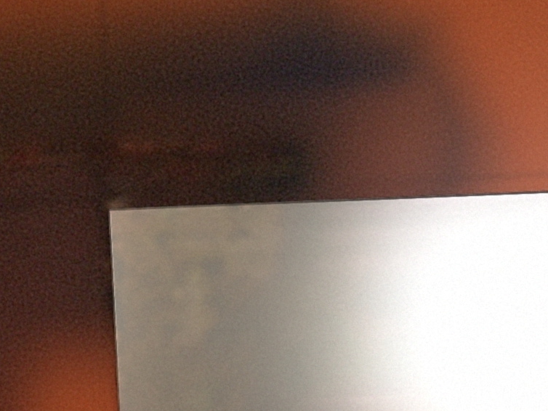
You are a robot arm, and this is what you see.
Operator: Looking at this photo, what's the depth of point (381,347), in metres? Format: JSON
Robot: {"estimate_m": 0.581}
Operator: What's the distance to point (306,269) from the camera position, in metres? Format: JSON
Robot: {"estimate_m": 0.583}
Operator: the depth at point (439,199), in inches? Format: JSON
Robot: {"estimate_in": 23.1}
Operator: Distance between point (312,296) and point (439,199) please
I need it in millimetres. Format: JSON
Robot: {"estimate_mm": 105}
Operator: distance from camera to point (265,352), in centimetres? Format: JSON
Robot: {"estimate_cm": 58.0}
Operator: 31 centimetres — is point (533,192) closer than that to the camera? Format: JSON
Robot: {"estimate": false}
